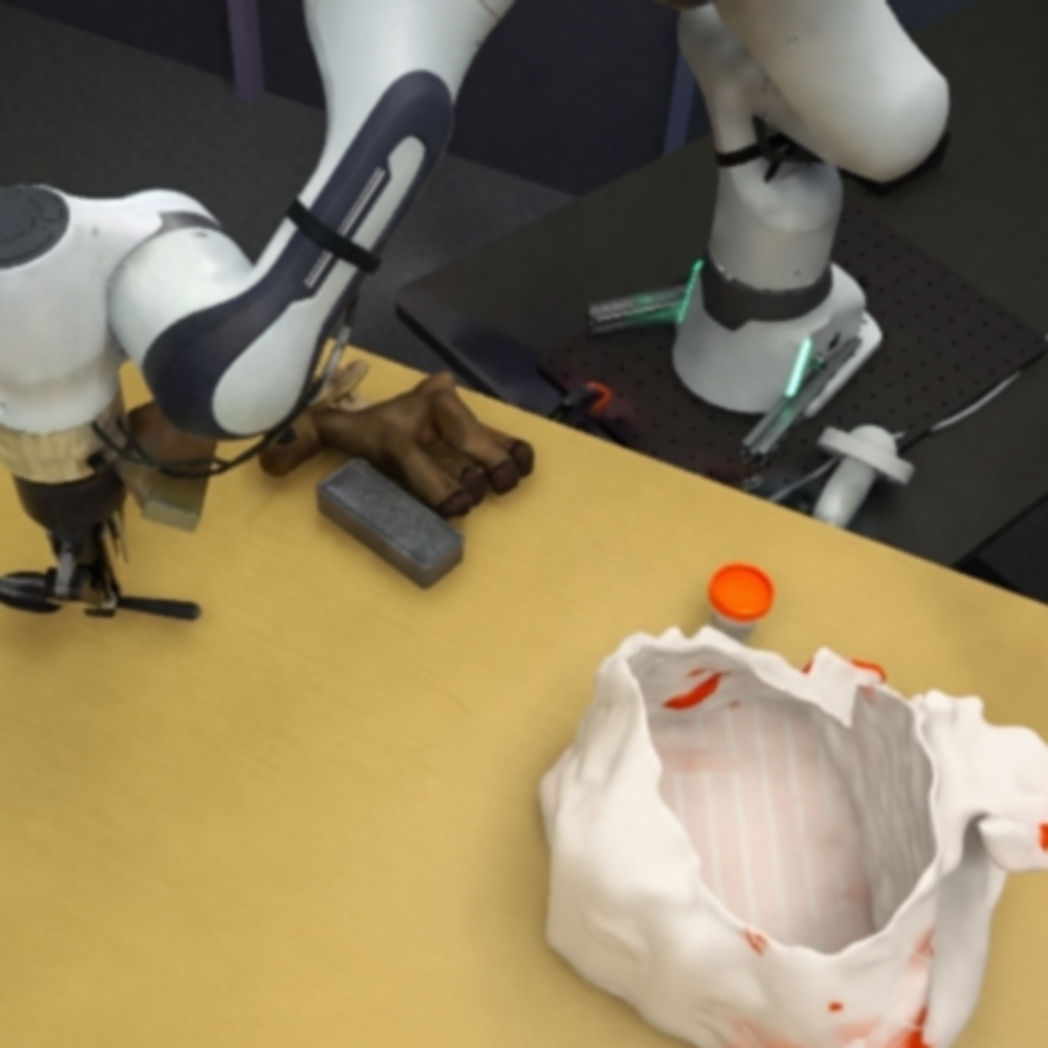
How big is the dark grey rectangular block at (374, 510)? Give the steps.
Real size ≈ 13.0 cm
Edges: (328, 476), (451, 568)
Size in pixels = √((451 − 328)² + (568 − 476)²) = 154 px
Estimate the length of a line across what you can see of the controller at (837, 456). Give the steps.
Real size ≈ 6.8 cm
Edges: (822, 435), (865, 495)
Size in pixels = √((865 − 822)² + (495 − 435)²) = 74 px
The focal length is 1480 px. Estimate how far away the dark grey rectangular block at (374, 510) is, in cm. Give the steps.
Distance from the camera = focal length × real size ÷ size in pixels = 1480 × 13.0 ÷ 154 = 124.9 cm
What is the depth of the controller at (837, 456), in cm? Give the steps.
Distance from the camera = focal length × real size ÷ size in pixels = 1480 × 6.8 ÷ 74 = 136.0 cm
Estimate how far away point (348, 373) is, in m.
1.24
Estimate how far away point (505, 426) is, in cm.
130.9
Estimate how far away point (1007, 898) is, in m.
1.06
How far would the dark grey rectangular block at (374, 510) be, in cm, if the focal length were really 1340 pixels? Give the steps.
Distance from the camera = focal length × real size ÷ size in pixels = 1340 × 13.0 ÷ 154 = 113.1 cm
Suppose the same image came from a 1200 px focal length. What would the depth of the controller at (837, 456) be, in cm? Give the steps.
Distance from the camera = focal length × real size ÷ size in pixels = 1200 × 6.8 ÷ 74 = 110.3 cm
